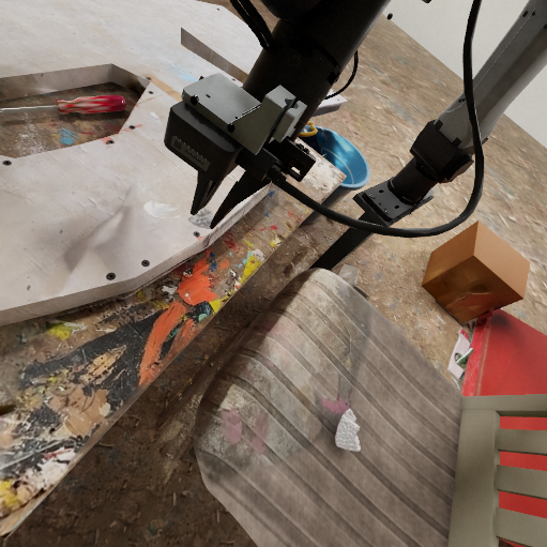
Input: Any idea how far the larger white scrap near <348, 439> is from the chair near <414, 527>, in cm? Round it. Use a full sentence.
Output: The actual distance between the larger white scrap near <348, 439> and the chair near <414, 527> is close to 17 cm.
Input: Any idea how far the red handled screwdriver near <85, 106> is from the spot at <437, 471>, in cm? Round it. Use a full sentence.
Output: The actual distance between the red handled screwdriver near <85, 106> and the spot at <437, 471> is close to 79 cm.
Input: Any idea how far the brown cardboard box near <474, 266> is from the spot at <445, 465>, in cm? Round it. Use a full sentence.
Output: The actual distance between the brown cardboard box near <474, 266> and the spot at <445, 465> is close to 85 cm.
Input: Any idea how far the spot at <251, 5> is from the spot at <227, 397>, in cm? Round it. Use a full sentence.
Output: The actual distance between the spot at <251, 5> and the spot at <227, 397> is close to 39 cm.
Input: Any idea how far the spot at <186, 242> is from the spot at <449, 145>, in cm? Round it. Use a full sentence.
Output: The actual distance between the spot at <186, 242> and the spot at <449, 145> is close to 41 cm.
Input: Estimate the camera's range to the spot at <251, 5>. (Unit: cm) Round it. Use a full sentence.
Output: The camera is separated from the spot at <251, 5> by 18 cm.
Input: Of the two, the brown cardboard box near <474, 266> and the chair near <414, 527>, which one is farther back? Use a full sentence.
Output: Checking the brown cardboard box near <474, 266> against the chair near <414, 527>, the farther from the camera turns out to be the brown cardboard box.
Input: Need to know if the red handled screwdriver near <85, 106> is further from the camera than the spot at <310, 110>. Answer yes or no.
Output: Yes
